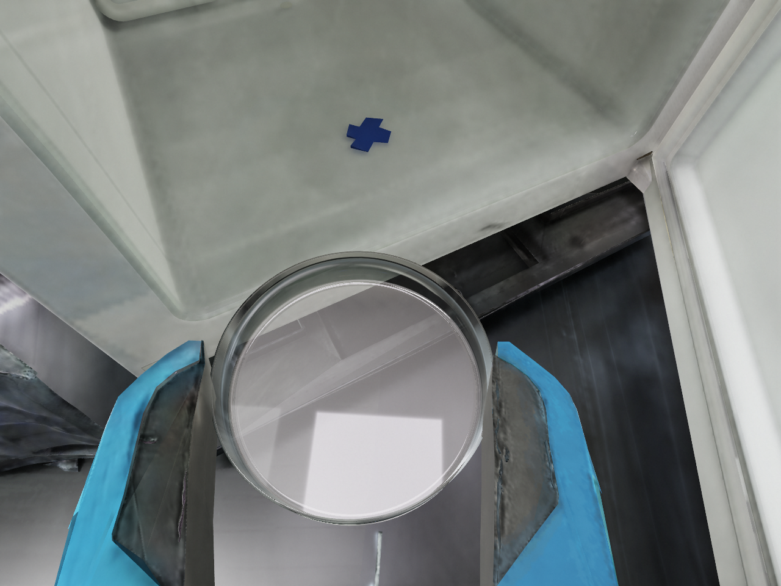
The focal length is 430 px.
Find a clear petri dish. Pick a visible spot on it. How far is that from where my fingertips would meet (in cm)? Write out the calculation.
Where the fingertips would meet: at (357, 362), depth ≈ 14.2 cm
Clear petri dish: at (400, 414), depth ≈ 14.6 cm
Ahead = object depth - fingertip depth = 14.6 - 14.2 = 0.4 cm
Right of the fingertips ≈ 1.4 cm
Down from the fingertips ≈ 1.9 cm
Distance = √(ahead² + right² + down²) = √(0.4² + 1.4² + 1.9²) = 2.4 cm
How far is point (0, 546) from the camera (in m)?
0.209
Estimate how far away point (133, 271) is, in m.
0.152
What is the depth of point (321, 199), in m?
0.224
